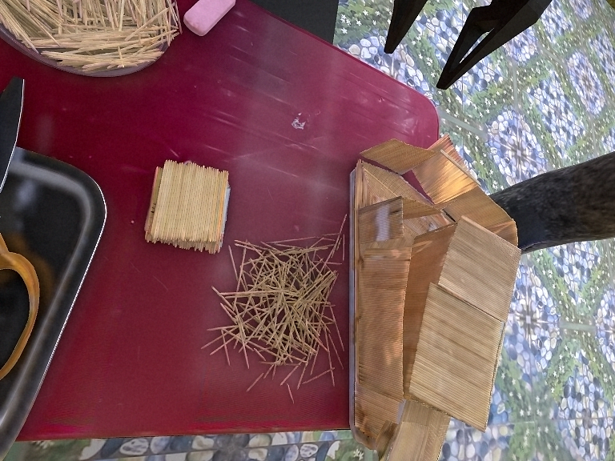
Compared with the spot at (123,392), is the pink rectangular block at (215,9) farther from the camera? Answer: yes
Could you work out the distance between the tan stick model house at (406,243) and the spot at (188,130) (cm)? Answer: 28 cm
Between the stick panel at (206,199) and the tan stick model house at (406,243), which is further from where the shot was taken? Answer: the tan stick model house
the depth at the spot at (331,350) (cm)? Answer: 30 cm
